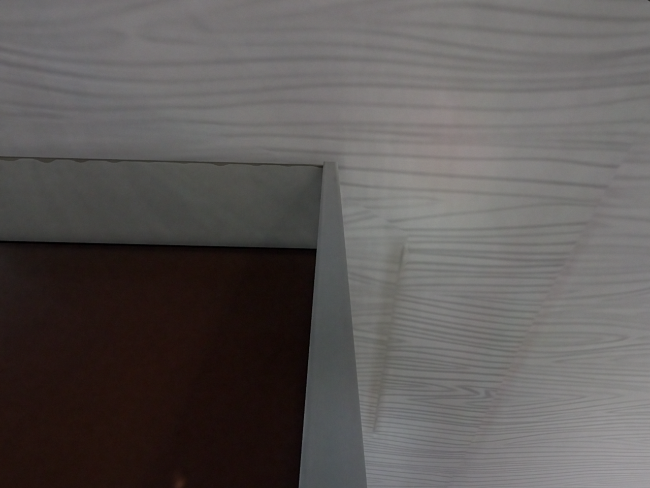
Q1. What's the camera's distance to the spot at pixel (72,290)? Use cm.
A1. 21.8 centimeters

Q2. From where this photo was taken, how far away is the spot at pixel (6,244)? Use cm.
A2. 27.4 centimeters

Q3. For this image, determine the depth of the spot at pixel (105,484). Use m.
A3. 0.116 meters

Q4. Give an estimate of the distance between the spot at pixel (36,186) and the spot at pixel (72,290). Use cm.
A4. 10.4 centimeters

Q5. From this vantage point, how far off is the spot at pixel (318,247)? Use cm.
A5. 12.0 centimeters

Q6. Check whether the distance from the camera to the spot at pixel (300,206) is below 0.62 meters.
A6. yes

